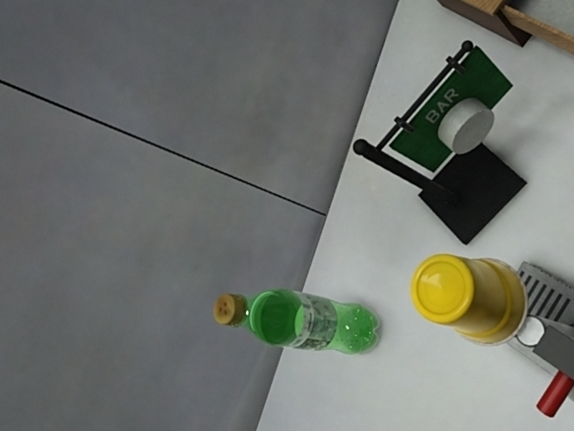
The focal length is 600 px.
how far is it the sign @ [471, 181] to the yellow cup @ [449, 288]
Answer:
roughly 0.298 metres
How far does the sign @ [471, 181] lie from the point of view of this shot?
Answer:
roughly 0.697 metres
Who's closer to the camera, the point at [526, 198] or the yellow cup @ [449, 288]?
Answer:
the yellow cup @ [449, 288]
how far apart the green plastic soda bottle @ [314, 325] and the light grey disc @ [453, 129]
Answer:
roughly 0.251 metres
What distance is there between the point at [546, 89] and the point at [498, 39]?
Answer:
roughly 0.100 metres
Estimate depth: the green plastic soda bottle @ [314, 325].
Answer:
roughly 0.643 metres
